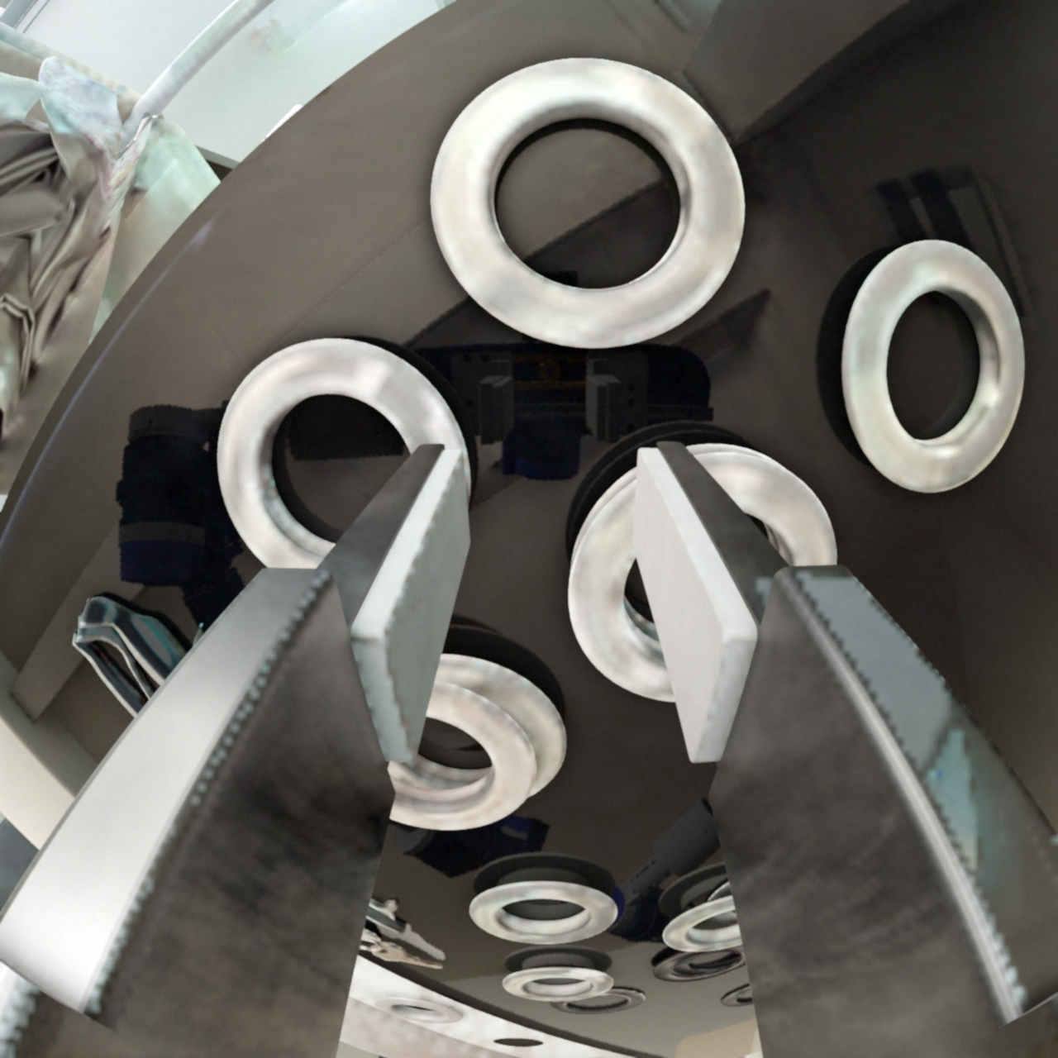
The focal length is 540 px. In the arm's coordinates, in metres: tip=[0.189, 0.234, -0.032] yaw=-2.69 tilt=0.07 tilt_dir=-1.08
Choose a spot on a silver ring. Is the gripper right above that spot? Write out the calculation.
Silver ring: at (270, 394)
Spot straight below the gripper: (550, 442)
Gap right in the image ≈ -0.064 m
Gap up in the image ≈ 0.017 m
Image right, in the arm's axes = (cos(yaw), sin(yaw)) = (cos(-2.69), sin(-2.69)) = (-0.900, -0.436)
Image up, in the arm's axes = (-sin(yaw), cos(yaw)) = (0.436, -0.900)
Move = gap right × image right + gap up × image up = -0.064 × (-0.900, -0.436) + 0.017 × (0.436, -0.900) = (0.065, 0.013) m
Goal = tip + move = (0.189, 0.234) + (0.065, 0.013) = (0.254, 0.247) m
Distance to move = √(0.065² + 0.013²) = 0.066 m
Lined up (within 0.02 m)? 0.066 ≥ 0.02, so no
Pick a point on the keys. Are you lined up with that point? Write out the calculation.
Keys: at (145, 640)
Spot straight below the gripper: (550, 442)
Gap right in the image ≈ -0.140 m
Gap up in the image ≈ -0.062 m
Image right, in the arm's axes = (cos(yaw), sin(yaw)) = (cos(-2.69), sin(-2.69)) = (-0.900, -0.436)
Image up, in the arm's axes = (-sin(yaw), cos(yaw)) = (0.436, -0.900)
Move = gap right × image right + gap up × image up = -0.140 × (-0.900, -0.436) + (-0.062) × (0.436, -0.900) = (0.099, 0.117) m
Goal = tip + move = (0.189, 0.234) + (0.099, 0.117) = (0.288, 0.351) m
Distance to move = √(0.099² + 0.117²) = 0.153 m
Lined up (within 0.02 m)? 0.153 ≥ 0.02, so no
